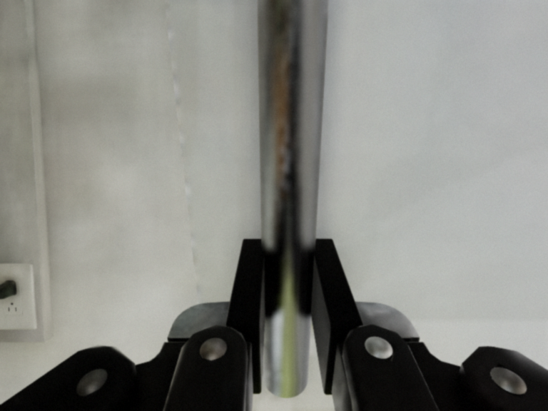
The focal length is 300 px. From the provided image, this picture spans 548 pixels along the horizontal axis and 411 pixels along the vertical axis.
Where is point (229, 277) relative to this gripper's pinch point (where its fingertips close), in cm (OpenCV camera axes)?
(-2.3, 1.1, 2.7)

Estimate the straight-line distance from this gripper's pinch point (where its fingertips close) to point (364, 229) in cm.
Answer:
3.8

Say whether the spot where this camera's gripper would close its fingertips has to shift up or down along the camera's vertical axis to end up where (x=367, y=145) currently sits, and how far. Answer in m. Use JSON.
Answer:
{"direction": "up", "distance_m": 0.041}

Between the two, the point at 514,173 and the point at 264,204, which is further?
the point at 514,173

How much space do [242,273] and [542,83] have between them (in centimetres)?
11.4

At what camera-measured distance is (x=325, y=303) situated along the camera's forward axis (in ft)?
0.219

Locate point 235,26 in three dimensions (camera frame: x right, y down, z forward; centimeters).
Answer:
(-1.2, -5.5, 9.2)

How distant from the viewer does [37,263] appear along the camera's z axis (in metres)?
0.552

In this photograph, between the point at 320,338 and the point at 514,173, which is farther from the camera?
the point at 514,173

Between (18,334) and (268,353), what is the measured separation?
0.696m

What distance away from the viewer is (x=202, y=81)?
0.321 ft

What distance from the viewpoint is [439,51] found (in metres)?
0.095

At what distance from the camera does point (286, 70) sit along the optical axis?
64 mm

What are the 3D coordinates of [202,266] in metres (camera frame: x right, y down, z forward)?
(-0.029, 0.025, 0.123)

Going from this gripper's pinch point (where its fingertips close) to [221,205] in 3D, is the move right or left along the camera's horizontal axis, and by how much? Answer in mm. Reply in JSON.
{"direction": "left", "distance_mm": 24}

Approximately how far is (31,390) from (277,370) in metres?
0.067

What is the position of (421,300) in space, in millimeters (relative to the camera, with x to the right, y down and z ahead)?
(63, 41, 129)

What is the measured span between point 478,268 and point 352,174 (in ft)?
0.223

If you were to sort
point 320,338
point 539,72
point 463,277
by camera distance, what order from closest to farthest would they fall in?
point 320,338
point 539,72
point 463,277

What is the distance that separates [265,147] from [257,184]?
0.127ft

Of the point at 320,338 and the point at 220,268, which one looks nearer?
the point at 320,338

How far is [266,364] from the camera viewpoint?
9.8 centimetres

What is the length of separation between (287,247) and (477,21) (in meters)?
0.090

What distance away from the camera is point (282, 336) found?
0.089 m

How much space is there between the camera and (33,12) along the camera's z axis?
0.534 meters

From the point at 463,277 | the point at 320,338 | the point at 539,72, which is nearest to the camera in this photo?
the point at 320,338

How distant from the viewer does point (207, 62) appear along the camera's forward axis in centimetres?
9.6
